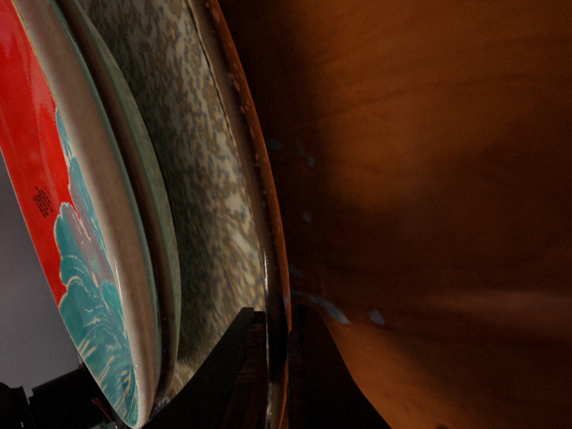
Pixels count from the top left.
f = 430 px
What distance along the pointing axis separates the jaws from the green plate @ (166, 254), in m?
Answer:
0.031
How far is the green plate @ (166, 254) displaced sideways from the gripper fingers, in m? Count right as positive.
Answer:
-0.033
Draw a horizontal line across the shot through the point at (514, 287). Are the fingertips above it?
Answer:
no
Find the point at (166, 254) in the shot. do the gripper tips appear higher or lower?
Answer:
lower
